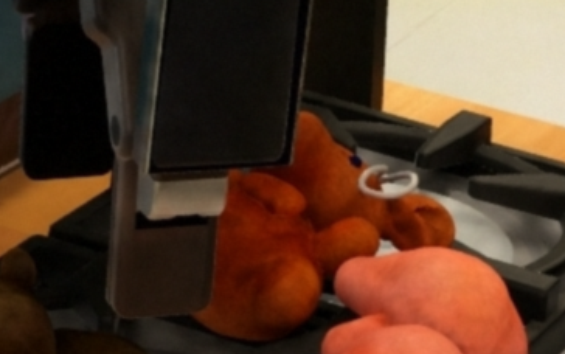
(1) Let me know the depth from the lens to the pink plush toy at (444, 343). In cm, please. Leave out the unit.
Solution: 78.4
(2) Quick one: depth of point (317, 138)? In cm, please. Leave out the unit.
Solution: 83.1
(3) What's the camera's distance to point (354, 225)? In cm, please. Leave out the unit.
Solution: 82.9
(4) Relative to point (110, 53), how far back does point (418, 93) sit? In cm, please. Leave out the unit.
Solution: 39.7
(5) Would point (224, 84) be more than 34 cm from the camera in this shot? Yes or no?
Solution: yes
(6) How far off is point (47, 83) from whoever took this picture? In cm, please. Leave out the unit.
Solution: 75.6
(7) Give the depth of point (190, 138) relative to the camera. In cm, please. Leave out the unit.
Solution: 65.8
